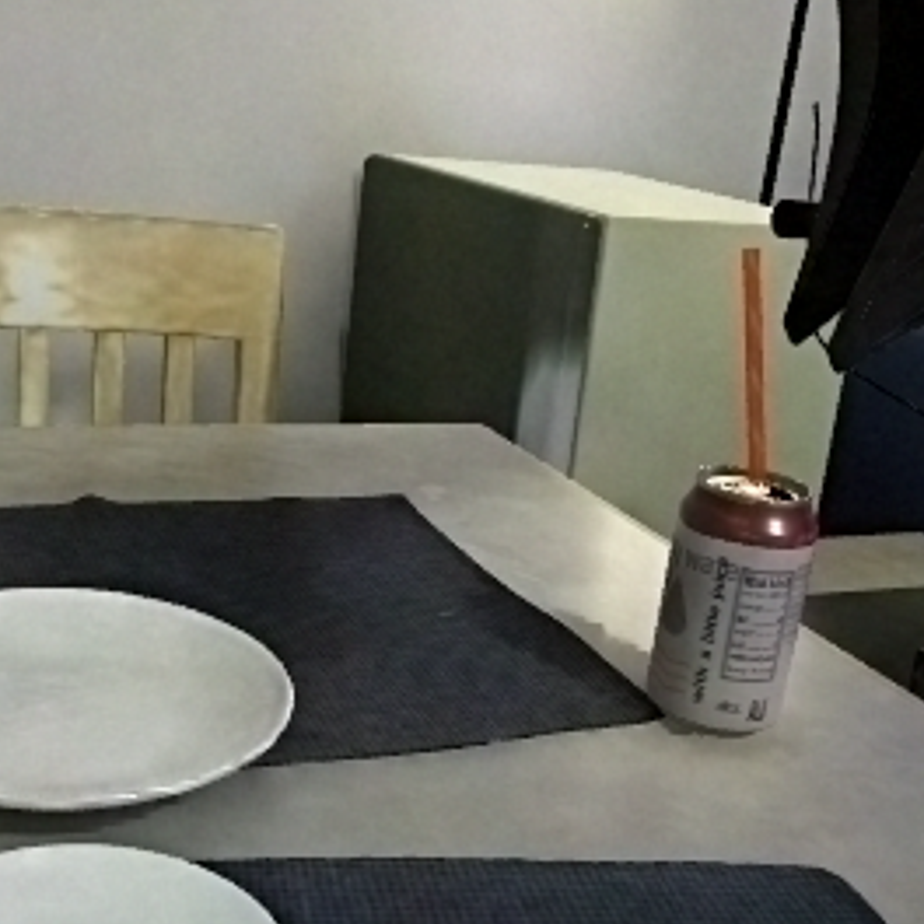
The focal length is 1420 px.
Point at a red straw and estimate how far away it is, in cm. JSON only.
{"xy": [750, 386], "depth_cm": 67.8}
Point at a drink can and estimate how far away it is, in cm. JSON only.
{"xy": [726, 582], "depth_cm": 65.4}
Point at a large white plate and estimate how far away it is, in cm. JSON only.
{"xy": [131, 719], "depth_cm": 62.1}
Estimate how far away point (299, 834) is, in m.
0.560
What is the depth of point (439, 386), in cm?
234.2
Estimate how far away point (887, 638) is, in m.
0.889
